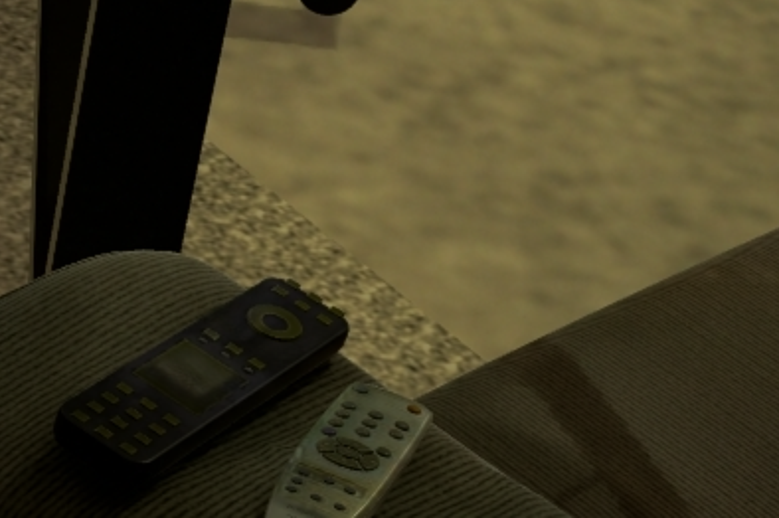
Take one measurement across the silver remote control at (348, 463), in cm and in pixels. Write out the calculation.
Actual span ~ 4.8 cm
Opposite edges: (306, 436), (389, 491)
Span in the image = sqrt((389 - 306)**2 + (491 - 436)**2) = 100 px
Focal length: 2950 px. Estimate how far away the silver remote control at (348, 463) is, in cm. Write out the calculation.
Depth = focal length * actual span / span in the image = 2950 * 4.8 / 100 = 141.6 cm
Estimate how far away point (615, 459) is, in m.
1.928
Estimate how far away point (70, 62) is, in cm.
264.9
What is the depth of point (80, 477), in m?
1.368
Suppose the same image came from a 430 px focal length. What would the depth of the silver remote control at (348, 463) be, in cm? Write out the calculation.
Depth = focal length * actual span / span in the image = 430 * 4.8 / 100 = 20.6 cm
